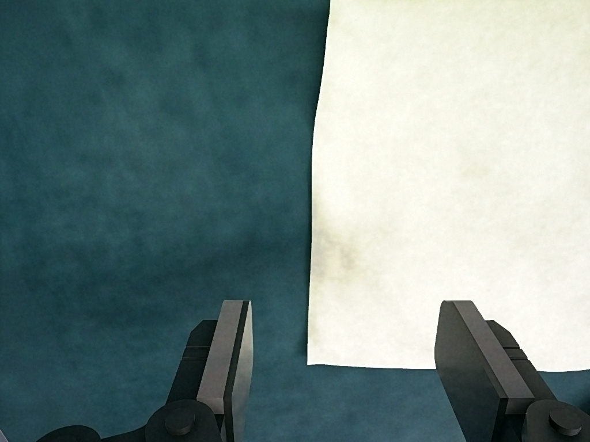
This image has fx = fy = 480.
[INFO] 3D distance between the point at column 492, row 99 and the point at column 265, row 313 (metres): 0.118
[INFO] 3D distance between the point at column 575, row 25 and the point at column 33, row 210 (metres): 0.195
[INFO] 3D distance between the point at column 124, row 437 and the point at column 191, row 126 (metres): 0.109
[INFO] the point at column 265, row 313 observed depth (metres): 0.200
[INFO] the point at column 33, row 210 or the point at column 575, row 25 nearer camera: point at column 575, row 25
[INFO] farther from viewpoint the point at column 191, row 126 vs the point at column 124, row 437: point at column 191, row 126
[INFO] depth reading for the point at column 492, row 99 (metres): 0.161
